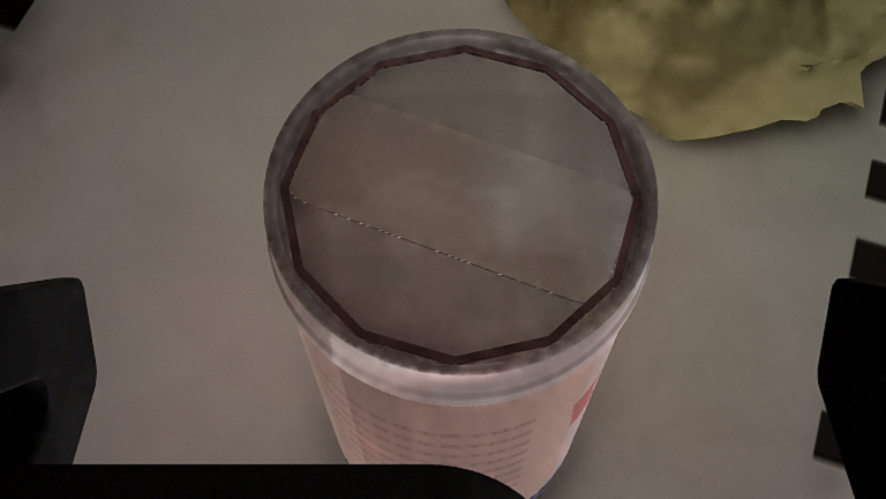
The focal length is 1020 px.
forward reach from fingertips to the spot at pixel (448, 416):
3.4cm
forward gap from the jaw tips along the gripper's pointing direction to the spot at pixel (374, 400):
3.8cm
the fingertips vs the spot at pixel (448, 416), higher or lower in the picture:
higher
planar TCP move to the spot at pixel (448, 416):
0.1cm to the left, 3.6cm down
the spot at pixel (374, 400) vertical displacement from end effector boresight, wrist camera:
3.5cm down
